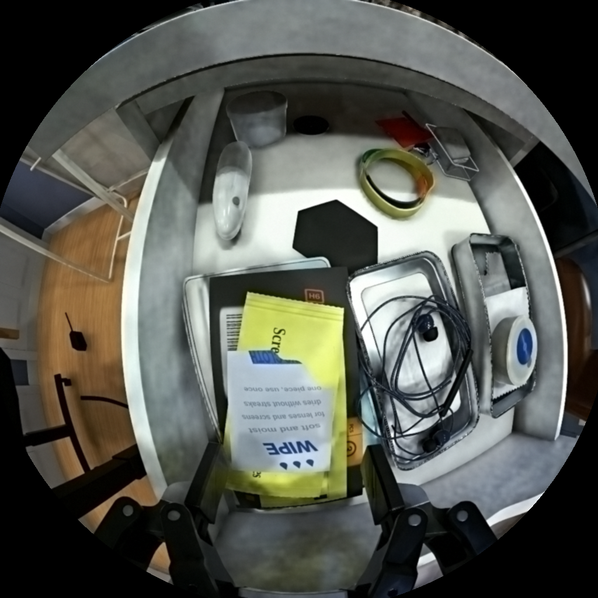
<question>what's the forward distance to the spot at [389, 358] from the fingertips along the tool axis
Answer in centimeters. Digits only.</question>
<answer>4.9</answer>
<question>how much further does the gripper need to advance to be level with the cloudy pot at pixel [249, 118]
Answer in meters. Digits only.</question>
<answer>0.091</answer>
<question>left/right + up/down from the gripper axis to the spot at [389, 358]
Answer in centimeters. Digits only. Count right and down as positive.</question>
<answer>(6.3, -2.6)</answer>
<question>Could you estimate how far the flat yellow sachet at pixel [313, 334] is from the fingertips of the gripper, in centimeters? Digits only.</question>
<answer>6.4</answer>
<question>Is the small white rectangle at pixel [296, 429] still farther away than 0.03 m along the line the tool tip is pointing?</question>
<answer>No.</answer>
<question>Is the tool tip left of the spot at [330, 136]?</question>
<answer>Yes.</answer>
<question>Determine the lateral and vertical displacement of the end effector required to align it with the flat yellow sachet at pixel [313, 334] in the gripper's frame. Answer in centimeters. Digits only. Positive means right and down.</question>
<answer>(1.0, -4.9)</answer>
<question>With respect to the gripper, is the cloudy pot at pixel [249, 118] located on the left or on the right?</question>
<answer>left</answer>
